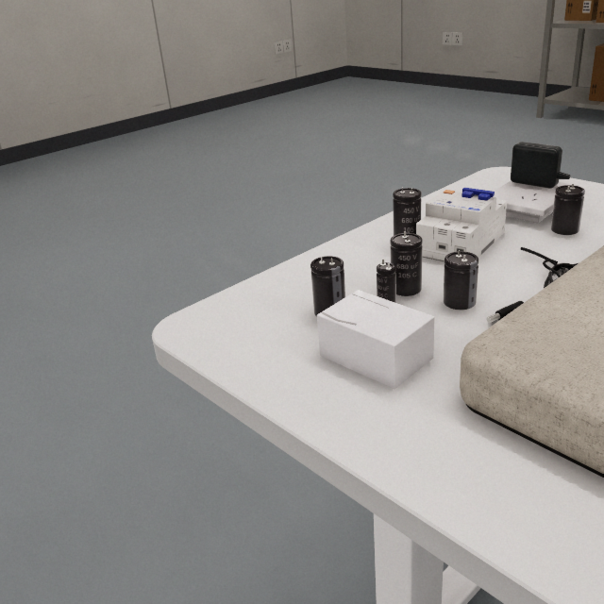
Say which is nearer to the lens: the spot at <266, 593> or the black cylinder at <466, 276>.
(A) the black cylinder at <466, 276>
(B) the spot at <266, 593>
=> A
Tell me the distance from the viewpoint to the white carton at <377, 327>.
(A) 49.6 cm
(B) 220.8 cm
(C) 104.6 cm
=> A
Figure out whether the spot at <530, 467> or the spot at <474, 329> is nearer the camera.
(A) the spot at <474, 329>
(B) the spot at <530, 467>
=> B
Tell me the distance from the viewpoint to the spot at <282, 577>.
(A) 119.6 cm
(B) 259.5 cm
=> A
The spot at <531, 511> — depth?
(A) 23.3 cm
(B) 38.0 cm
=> B
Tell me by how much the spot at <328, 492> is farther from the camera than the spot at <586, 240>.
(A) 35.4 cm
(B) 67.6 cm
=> B
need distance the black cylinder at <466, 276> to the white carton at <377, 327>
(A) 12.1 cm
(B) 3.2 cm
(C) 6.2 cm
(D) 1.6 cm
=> A
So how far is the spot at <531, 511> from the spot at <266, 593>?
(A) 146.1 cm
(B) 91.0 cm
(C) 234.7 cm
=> B
